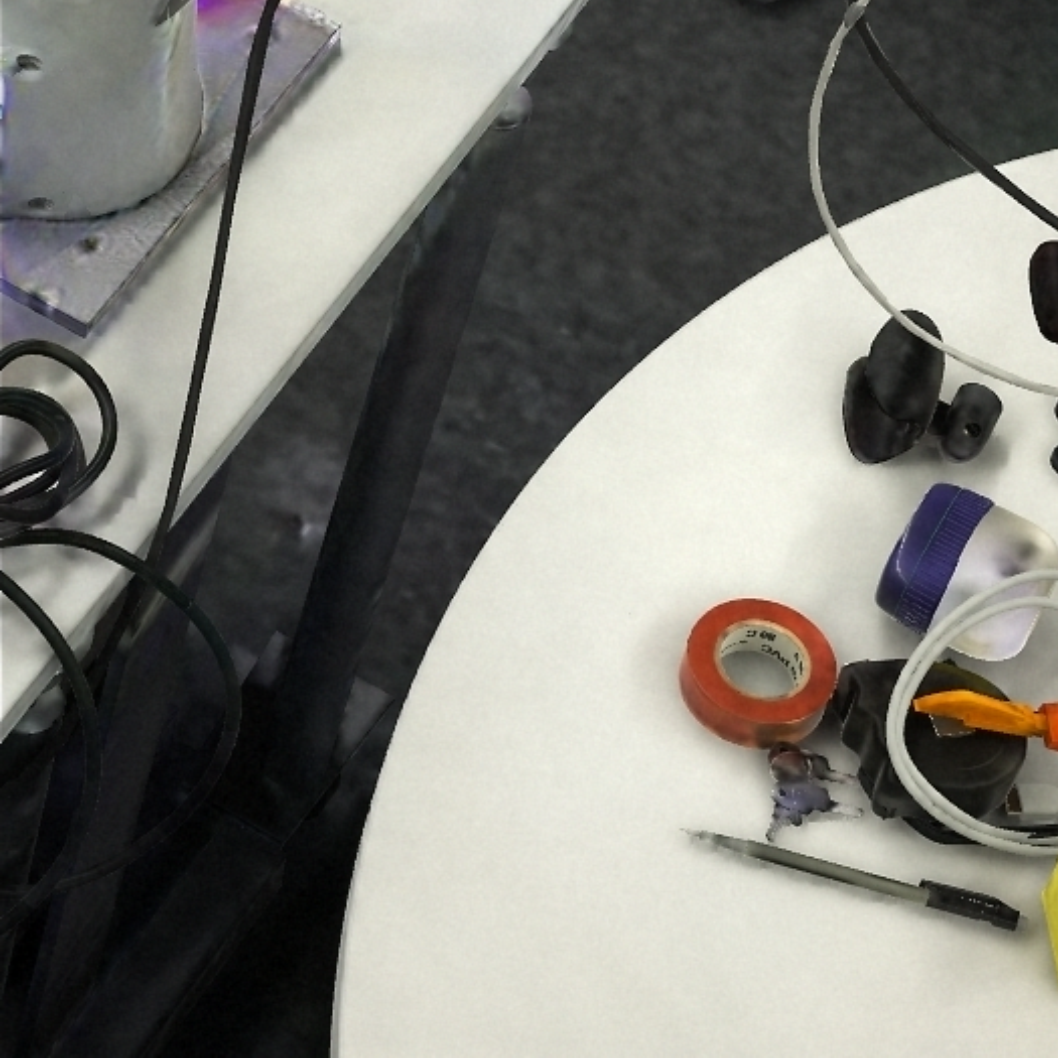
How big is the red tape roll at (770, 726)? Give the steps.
Actual size ≈ 6.5 cm
Opposite edges: (685, 645), (828, 702)
Size in the image = sqrt((828 - 685)^2 + (702 - 645)^2) = 154 px
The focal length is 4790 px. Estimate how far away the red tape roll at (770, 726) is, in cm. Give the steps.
Distance from the camera = focal length * actual size / size in the image = 4790 * 6.5 / 154 = 202.2 cm
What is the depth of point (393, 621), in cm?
292.9
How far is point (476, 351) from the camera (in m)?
3.068
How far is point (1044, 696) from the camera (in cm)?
209.1
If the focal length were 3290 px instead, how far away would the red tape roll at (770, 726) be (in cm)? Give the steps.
Distance from the camera = focal length * actual size / size in the image = 3290 * 6.5 / 154 = 138.9 cm
